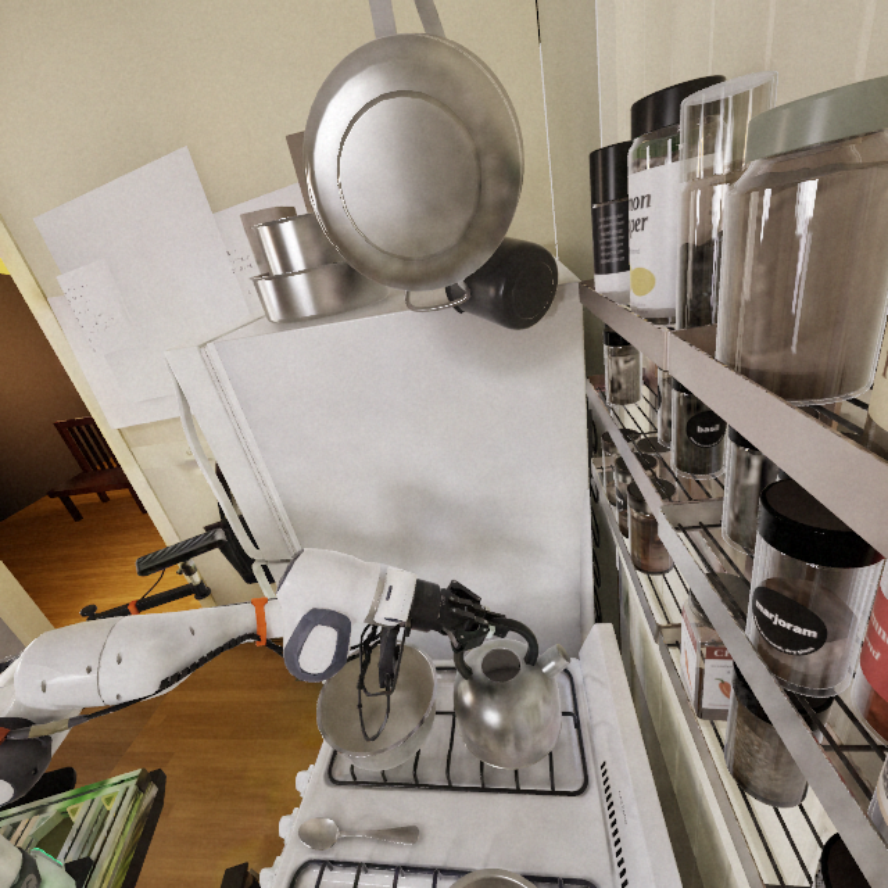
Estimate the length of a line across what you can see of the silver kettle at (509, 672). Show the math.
Actual span ≈ 24.4 cm
Edge pixels: (496, 767), (517, 620)
Span in the image = √((517 - 496)² + (767 - 620)²) = 148 px
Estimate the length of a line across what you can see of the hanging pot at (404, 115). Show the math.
Actual span ≈ 22.4 cm
Edge pixels: (312, 104), (513, 219)
Span in the image = √((513 - 312)² + (219 - 104)²) = 232 px
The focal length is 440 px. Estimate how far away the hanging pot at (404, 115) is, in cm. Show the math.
Depth = focal length · actual span / span in the image = 440 · 22.4 / 232 = 42.5 cm
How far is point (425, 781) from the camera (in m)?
0.77
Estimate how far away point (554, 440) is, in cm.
77.6
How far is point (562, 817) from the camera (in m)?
0.67
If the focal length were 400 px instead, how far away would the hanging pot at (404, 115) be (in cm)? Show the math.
Depth = focal length · actual span / span in the image = 400 · 22.4 / 232 = 38.6 cm
